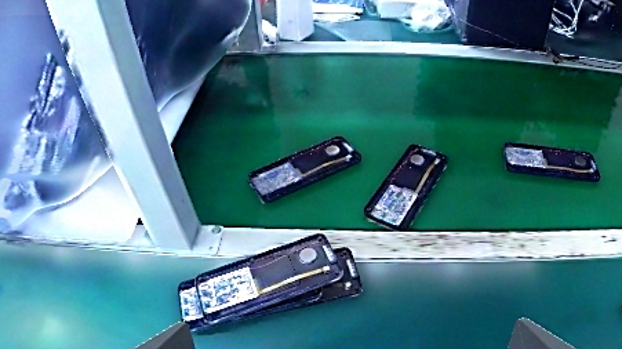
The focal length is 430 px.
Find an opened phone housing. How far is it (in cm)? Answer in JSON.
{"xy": [407, 175], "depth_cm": 52.0}
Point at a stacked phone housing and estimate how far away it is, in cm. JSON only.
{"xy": [215, 298], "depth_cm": 37.6}
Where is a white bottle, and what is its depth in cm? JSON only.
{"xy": [298, 28], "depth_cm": 75.1}
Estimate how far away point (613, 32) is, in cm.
87.5
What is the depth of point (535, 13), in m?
0.715
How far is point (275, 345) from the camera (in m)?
0.374
